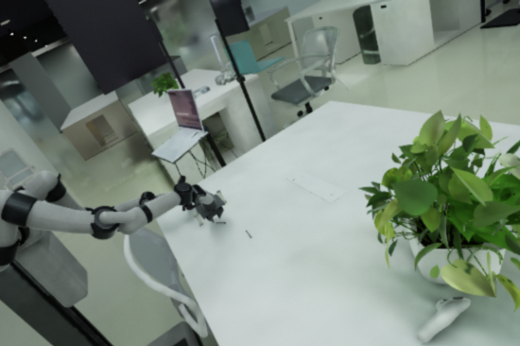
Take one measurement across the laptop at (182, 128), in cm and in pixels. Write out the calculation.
Physical span ≈ 38.1 cm
Edge pixels: (174, 163), (192, 90)
Span in the image = √((192 − 174)² + (163 − 90)²) = 75 px
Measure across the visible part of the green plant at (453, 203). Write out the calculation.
Physical span ≈ 38.3 cm
Edge pixels: (428, 279), (483, 117)
Span in the image = √((483 − 428)² + (279 − 117)²) = 171 px
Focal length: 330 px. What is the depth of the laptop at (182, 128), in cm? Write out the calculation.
Depth = focal length × physical span ÷ span in the image = 330 × 38.1 ÷ 75 = 167.6 cm
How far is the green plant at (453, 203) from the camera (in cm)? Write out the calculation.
Depth = focal length × physical span ÷ span in the image = 330 × 38.3 ÷ 171 = 73.9 cm
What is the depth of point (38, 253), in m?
1.062
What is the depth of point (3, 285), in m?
1.086
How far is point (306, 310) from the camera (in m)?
0.855
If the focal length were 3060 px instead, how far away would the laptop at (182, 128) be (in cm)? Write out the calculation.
Depth = focal length × physical span ÷ span in the image = 3060 × 38.1 ÷ 75 = 1554.5 cm
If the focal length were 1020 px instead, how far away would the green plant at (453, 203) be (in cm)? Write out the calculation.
Depth = focal length × physical span ÷ span in the image = 1020 × 38.3 ÷ 171 = 228.5 cm
